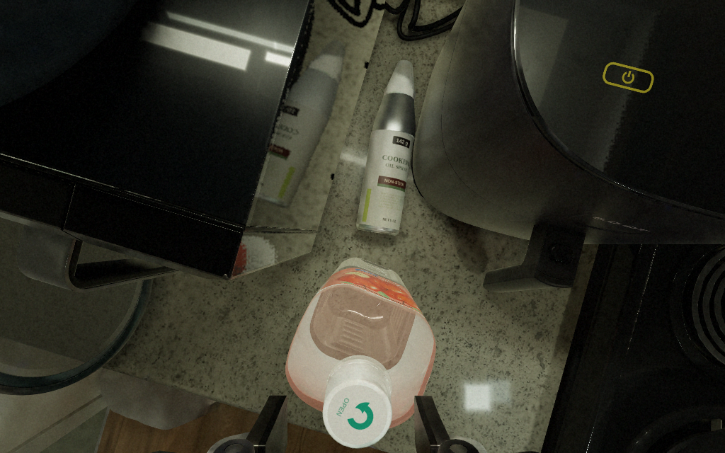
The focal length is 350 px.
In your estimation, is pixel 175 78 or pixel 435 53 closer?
pixel 175 78

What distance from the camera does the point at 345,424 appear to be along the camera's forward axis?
14.7cm

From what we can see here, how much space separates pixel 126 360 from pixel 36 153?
377mm

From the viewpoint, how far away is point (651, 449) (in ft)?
1.38

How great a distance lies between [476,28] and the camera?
0.751 feet

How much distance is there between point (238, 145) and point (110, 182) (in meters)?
0.07

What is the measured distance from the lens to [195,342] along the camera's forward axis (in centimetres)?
45.2

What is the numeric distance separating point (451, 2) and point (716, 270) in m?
0.45

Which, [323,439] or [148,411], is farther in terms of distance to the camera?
[323,439]

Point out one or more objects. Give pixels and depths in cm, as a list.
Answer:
- air fryer (444, 192): 35.7 cm
- black cable (417, 3): 42.5 cm

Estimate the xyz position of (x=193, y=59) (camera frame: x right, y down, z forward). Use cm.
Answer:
(-8.5, -8.4, 17.5)

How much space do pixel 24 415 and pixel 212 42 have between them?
0.96 m

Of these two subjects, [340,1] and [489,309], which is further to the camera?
[489,309]

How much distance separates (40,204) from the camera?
17.5 centimetres

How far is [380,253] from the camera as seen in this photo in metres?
0.45

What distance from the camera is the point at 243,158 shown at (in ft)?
0.57

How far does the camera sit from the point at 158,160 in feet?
0.57

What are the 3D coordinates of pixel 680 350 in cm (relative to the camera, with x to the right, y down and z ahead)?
(36.2, 14.1, 39.4)
